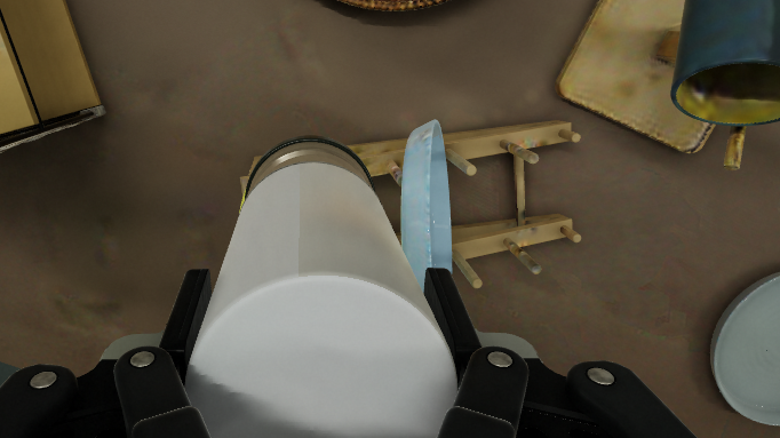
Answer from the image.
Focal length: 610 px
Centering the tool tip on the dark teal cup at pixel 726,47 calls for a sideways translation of 10.2 in right.
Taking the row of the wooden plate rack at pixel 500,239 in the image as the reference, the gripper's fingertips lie below it.
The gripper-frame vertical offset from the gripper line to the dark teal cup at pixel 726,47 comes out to 1.3 in up.
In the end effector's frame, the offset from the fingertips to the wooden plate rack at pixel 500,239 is 7.2 in right, 6.8 in down and 14.6 in forward.
